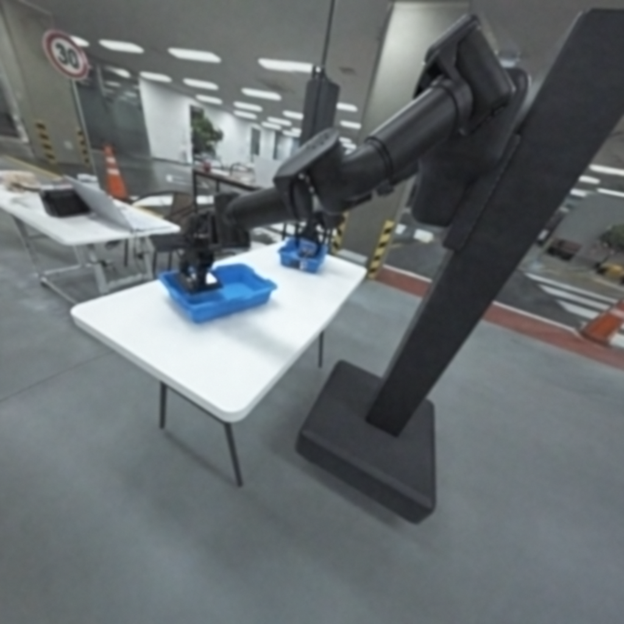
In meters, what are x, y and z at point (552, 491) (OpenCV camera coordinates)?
(1.328, 0.992, 1.293)

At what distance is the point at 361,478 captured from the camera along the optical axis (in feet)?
3.090

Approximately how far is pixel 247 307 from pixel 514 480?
172.6cm

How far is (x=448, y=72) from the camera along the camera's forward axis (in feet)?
1.262

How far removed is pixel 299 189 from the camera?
446 mm

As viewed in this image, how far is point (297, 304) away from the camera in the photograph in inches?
36.10

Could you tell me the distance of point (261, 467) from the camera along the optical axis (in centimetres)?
110.5

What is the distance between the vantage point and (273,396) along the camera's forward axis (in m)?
1.442

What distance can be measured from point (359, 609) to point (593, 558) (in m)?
1.156

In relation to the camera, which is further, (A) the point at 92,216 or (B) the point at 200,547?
(A) the point at 92,216

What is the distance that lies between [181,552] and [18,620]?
403 mm

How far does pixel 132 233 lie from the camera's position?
51.91 inches

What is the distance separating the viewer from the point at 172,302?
30.10 inches

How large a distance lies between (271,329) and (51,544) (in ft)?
3.410

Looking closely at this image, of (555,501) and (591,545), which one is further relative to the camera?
(555,501)

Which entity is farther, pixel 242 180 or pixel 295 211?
pixel 242 180

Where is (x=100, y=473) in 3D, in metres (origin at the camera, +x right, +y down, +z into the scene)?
(-0.873, 0.667, 0.968)
